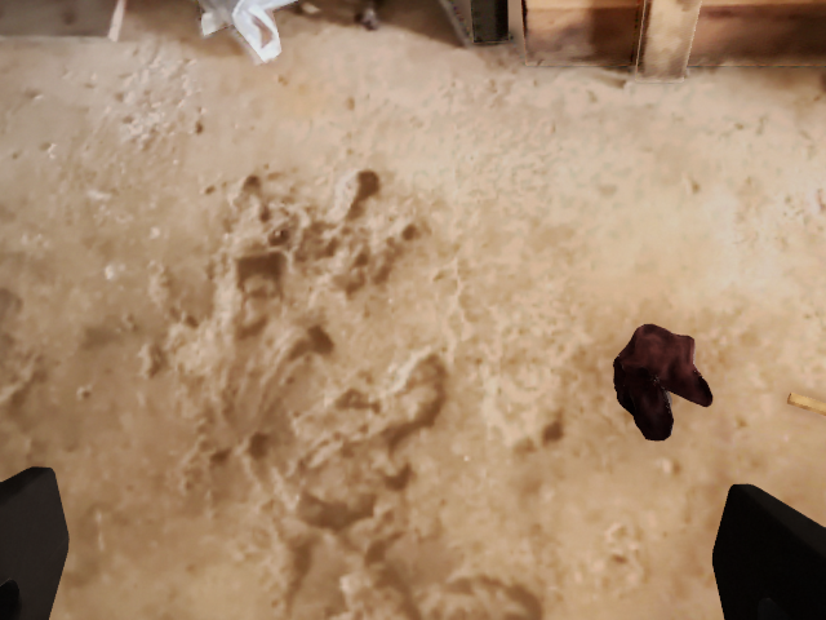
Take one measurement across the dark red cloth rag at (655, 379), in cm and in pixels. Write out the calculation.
Real size: about 8.1 cm
Edges: (622, 405), (695, 351)
Size in the image = sqrt((695 - 622)^2 + (405 - 351)^2) = 91 px
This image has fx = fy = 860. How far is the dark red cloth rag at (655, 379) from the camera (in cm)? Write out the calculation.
Distance from the camera = focal length * real size / size in the image = 860 * 8.1 / 91 = 76.5 cm
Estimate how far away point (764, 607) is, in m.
0.104
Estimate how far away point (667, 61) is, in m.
0.831
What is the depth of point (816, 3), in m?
0.757
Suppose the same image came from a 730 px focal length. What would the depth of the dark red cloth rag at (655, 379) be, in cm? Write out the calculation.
Distance from the camera = focal length * real size / size in the image = 730 * 8.1 / 91 = 65.0 cm
